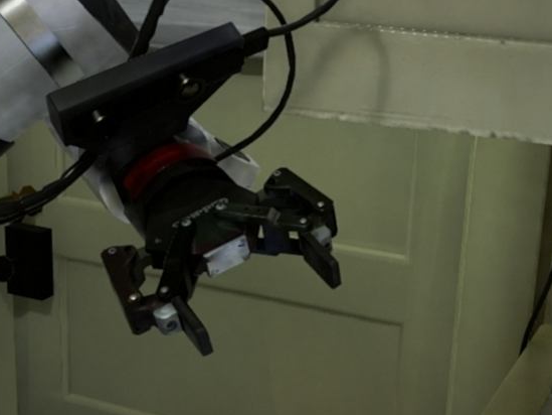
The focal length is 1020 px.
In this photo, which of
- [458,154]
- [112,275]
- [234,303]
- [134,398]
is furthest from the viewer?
[134,398]

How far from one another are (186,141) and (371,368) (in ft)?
3.067

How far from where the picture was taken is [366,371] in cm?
158.5

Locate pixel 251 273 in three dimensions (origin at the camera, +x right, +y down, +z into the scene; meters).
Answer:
(-0.038, 0.105, 1.623)

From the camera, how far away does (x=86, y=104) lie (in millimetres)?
651

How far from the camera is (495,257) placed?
51.63 inches

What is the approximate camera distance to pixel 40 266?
1.765m

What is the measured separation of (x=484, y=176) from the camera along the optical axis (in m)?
1.294

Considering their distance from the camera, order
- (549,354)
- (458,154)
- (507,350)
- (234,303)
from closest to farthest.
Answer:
(549,354) < (507,350) < (458,154) < (234,303)

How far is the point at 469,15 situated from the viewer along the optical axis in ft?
2.434

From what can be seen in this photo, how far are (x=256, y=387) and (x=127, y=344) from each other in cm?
25.3

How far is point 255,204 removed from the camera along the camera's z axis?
2.251ft

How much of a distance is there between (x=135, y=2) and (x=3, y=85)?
91.8 cm

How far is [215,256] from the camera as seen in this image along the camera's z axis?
2.151 feet

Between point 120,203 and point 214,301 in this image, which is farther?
point 214,301

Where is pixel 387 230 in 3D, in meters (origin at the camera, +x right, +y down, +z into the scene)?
(0.167, 0.034, 1.515)

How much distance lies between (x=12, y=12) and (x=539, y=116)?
0.374 meters

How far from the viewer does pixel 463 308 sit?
53.05 inches

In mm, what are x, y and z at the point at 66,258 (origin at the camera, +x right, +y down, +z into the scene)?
(-360, 88, 1787)

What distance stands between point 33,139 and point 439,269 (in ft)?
2.399

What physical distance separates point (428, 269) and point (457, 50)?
777mm

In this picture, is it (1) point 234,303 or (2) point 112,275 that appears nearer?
(2) point 112,275
